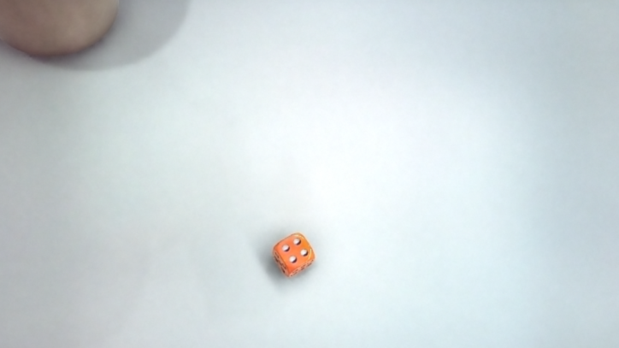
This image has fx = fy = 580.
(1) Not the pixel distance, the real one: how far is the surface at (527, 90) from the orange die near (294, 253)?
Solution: around 5.5 in
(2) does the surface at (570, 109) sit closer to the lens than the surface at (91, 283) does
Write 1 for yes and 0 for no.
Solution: 0
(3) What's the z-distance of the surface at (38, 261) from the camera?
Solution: around 8.1 in
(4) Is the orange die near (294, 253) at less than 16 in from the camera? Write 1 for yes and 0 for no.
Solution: 1
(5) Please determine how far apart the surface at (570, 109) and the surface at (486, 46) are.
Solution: around 1.9 in
